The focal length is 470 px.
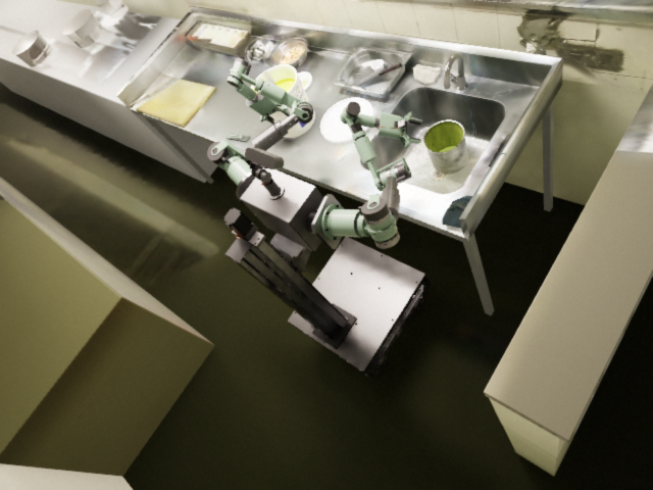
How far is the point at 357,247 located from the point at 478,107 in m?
0.94

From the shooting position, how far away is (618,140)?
6.730ft

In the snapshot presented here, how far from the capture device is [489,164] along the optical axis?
1.87 m

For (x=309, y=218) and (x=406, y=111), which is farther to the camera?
(x=406, y=111)

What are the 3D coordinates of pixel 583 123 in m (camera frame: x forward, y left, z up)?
(2.086, -1.142, 0.543)

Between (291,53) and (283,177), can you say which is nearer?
(283,177)

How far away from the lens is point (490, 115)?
2122 mm

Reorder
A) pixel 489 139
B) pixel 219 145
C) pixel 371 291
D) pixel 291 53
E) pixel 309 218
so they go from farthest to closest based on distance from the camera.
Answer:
pixel 291 53, pixel 371 291, pixel 489 139, pixel 219 145, pixel 309 218

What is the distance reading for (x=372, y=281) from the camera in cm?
245.8

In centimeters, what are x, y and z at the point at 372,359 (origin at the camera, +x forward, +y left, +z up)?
(227.7, -22.6, -55.8)

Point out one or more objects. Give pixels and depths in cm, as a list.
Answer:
- silver sink tap spout (461, 66): 203.6 cm
- round container (257, 49): 283.1 cm
- rectangular pan (360, 61): 247.2 cm
- steel container (442, 140): 229.0 cm
- cutting board (185, 94): 297.1 cm
- rectangular container (223, 35): 303.1 cm

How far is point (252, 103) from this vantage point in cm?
204.3

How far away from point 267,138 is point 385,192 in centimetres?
58.8

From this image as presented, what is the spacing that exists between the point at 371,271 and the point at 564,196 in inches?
46.20

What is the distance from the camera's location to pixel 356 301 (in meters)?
2.44

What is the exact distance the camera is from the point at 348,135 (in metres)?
2.25

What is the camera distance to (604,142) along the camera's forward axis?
2110 millimetres

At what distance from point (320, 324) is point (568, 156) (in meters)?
1.48
